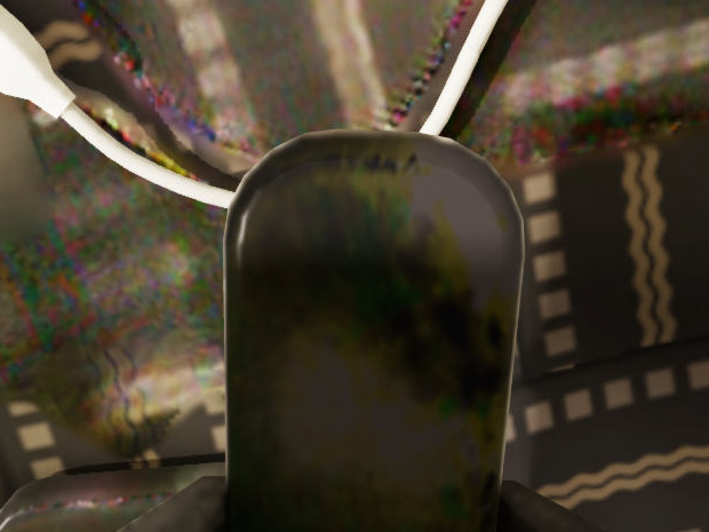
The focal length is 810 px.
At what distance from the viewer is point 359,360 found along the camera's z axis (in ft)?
0.293

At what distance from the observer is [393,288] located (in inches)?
3.44

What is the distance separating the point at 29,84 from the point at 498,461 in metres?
0.094

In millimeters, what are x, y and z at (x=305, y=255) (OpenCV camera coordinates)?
(-5, -1, 87)

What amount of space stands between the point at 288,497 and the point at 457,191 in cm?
4.0

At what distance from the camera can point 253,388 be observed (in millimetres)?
90

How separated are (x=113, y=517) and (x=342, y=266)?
0.091m

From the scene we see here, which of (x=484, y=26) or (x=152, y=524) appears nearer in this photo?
(x=152, y=524)

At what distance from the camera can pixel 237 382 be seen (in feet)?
0.297

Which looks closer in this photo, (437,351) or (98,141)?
(437,351)

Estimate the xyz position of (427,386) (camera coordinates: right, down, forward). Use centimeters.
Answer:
(0.8, 1.4, 9.0)

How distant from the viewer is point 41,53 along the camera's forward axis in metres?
0.135

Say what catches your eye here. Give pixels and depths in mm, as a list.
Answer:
- dark keypad phone (383,312): 88 mm

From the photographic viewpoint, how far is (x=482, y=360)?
0.089 metres

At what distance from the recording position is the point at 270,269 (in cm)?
8.7

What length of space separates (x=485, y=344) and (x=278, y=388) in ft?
0.077

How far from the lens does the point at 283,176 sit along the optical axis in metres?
0.085
